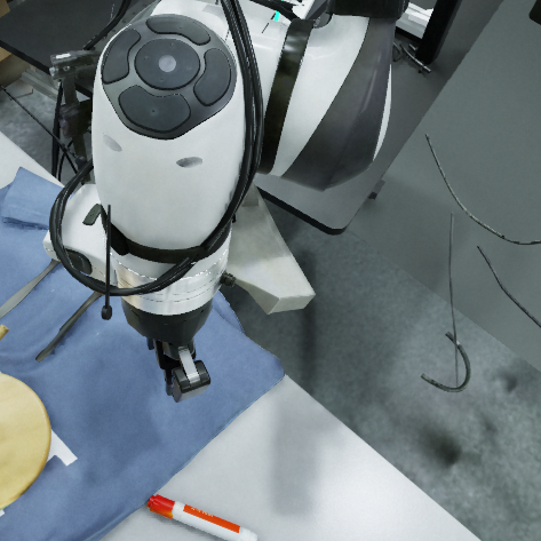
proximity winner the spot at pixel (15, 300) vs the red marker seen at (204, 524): the red marker seen at (204, 524)
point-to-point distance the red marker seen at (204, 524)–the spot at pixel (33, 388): 25 cm
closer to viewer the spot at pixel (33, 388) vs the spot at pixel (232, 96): the spot at pixel (232, 96)
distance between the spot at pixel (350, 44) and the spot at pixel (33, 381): 50 cm
